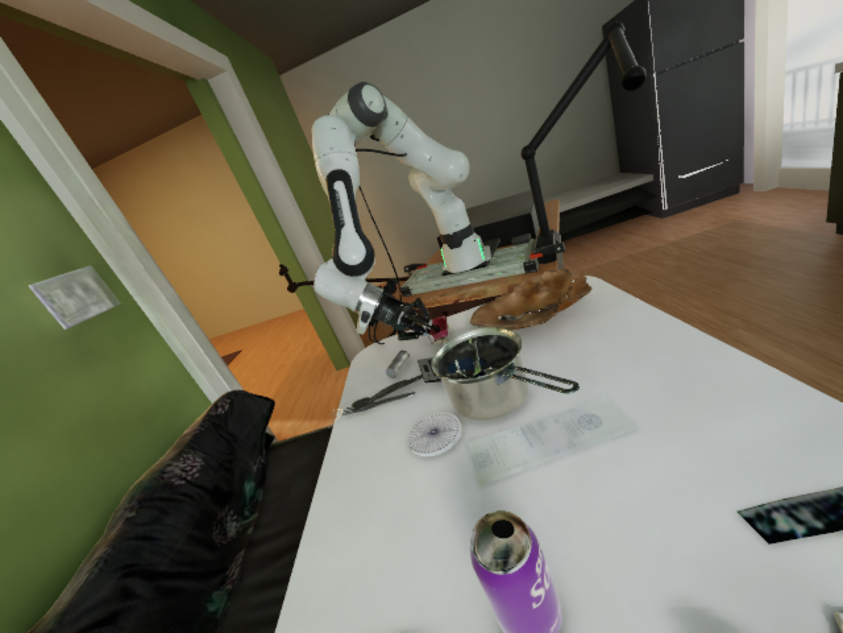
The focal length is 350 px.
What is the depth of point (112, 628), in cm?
59.4
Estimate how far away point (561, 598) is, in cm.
36.5
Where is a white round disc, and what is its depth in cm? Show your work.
Pixel: (447, 425)
Edges: (409, 446), (459, 422)
Span in pixels = sqrt((459 - 409)^2 + (446 - 422)^2) = 55 px
True span ≈ 10.0 cm
Depth = focal length * true span / span in pixels = 350 * 10.0 / 55 = 63.6 cm
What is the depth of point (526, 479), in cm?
50.2
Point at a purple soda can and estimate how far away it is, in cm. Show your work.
Pixel: (498, 571)
Edges: (482, 587), (546, 564)
Span in pixels = sqrt((546 - 482)^2 + (587 - 564)^2) = 68 px
True span ≈ 6.1 cm
Depth = focal length * true span / span in pixels = 350 * 6.1 / 68 = 31.4 cm
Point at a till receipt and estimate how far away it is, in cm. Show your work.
Pixel: (590, 423)
Edges: (473, 464), (624, 413)
Span in pixels = sqrt((624 - 473)^2 + (464 - 413)^2) = 159 px
True span ≈ 24.5 cm
Depth = focal length * true span / span in pixels = 350 * 24.5 / 159 = 53.9 cm
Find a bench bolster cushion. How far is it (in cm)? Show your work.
Pixel: (183, 547)
Edges: (124, 497), (238, 578)
Span in pixels = sqrt((238 - 124)^2 + (578 - 497)^2) = 140 px
True span ≈ 32.2 cm
Depth = focal length * true span / span in pixels = 350 * 32.2 / 140 = 80.5 cm
